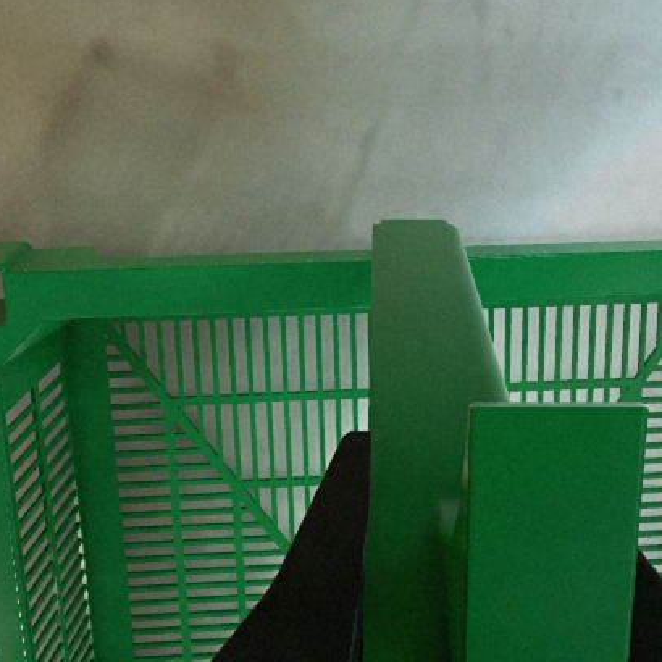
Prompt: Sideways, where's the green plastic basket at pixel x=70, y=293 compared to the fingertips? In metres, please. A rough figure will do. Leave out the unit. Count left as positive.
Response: +0.09

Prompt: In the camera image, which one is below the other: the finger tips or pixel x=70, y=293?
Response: The finger tips

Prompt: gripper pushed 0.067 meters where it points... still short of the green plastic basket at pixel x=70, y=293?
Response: Yes

